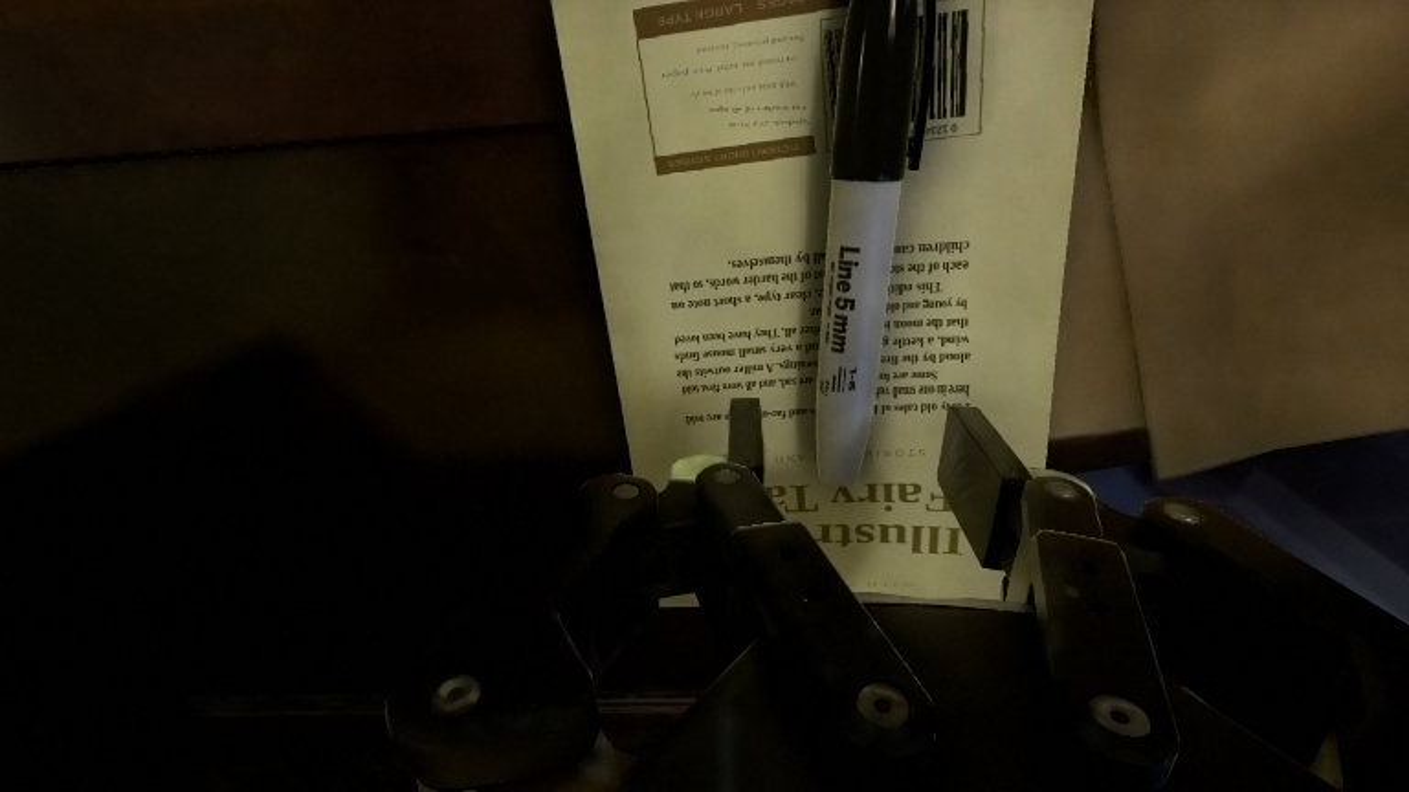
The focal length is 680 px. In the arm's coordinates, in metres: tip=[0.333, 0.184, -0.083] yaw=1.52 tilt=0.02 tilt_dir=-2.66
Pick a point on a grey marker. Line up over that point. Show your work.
Grey marker: pixel (841, 367)
Spot straight below the gripper: (840, 408)
Offset right in the image ≈ -0.001 m
Offset up in the image ≈ 0.012 m
Image right, in the arm's axes = (cos(yaw), sin(yaw)) = (cos(1.52), sin(1.52)) = (0.051, 0.999)
Image up, in the arm's axes = (-sin(yaw), cos(yaw)) = (-0.999, 0.051)
Move = offset right * image right + offset up * image up = -0.001 * (0.051, 0.999) + 0.012 * (-0.999, 0.051) = (-0.012, 0.000) m
Goal = tip + move = (0.333, 0.184) + (-0.012, 0.000) = (0.321, 0.184) m
Distance to move = sqrt((-0.012)^2 + 0.000^2) = 0.012 m
Lined up to begin with (within 0.02 m)? 0.012 < 0.02, so yes
